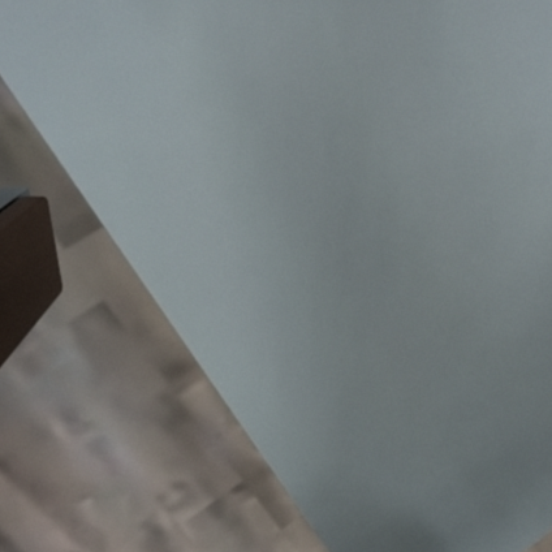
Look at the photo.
The distance from the camera to the point at (x=115, y=214) is 0.162 metres.
A string stretched from the point at (x=219, y=34) to the point at (x=115, y=216) would measure 0.055 metres.
The estimated depth of the point at (x=219, y=34) from the camera is 0.154 metres.
Comparing the point at (x=22, y=206) with the point at (x=115, y=216), the nearer to the camera is the point at (x=22, y=206).
From the viewpoint, the point at (x=538, y=445) is farther than the point at (x=279, y=259) by approximately 0.052 metres.
The point at (x=543, y=206) is at a depth of 0.197 metres.
The point at (x=543, y=206) and the point at (x=279, y=259) are 0.093 metres apart.
The direct distance between the point at (x=22, y=206) and the point at (x=115, y=214) works out to 0.081 metres.
